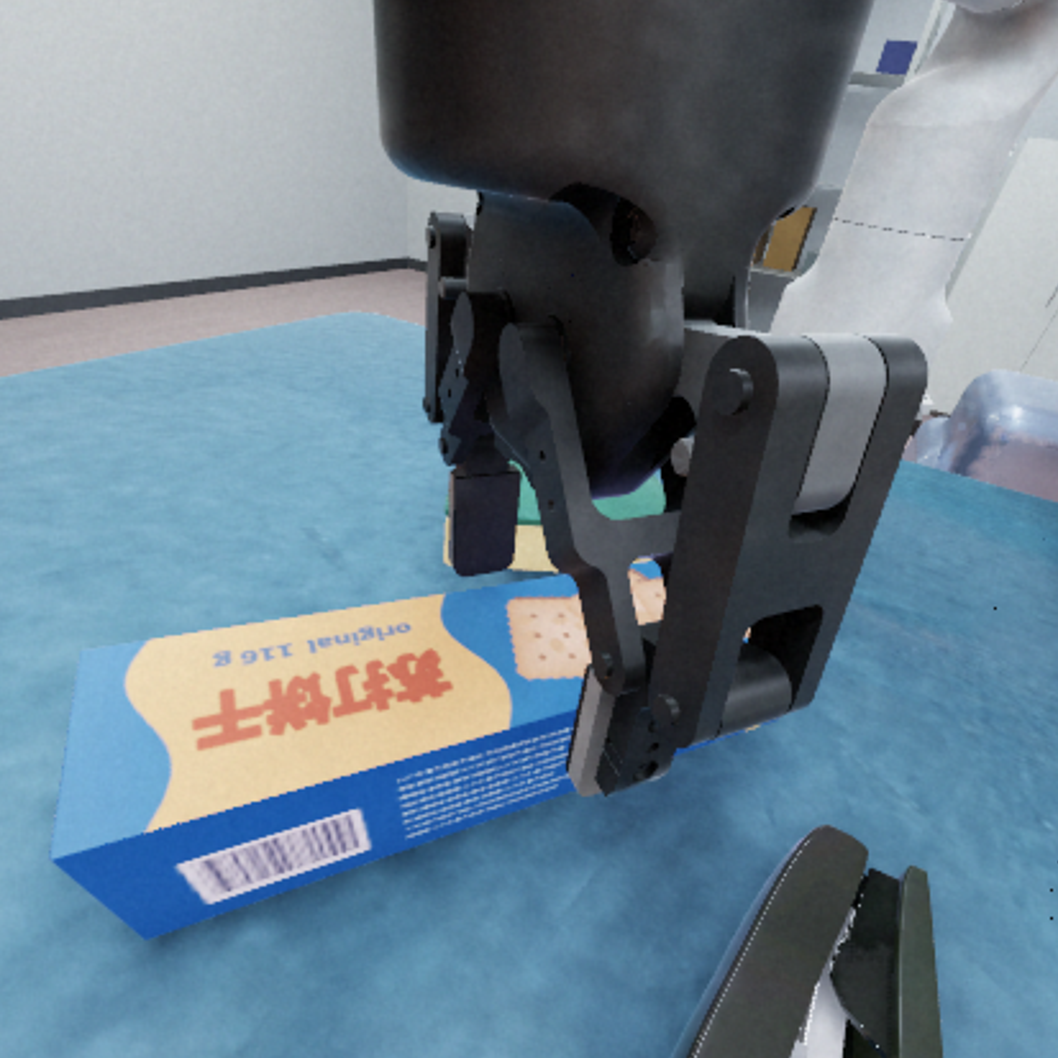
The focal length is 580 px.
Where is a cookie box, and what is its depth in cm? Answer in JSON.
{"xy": [318, 703], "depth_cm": 14.9}
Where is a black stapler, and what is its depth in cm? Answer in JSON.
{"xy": [841, 992], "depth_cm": 13.2}
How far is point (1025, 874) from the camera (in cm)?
18.9
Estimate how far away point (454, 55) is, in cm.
7.3
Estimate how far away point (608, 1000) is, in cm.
14.7
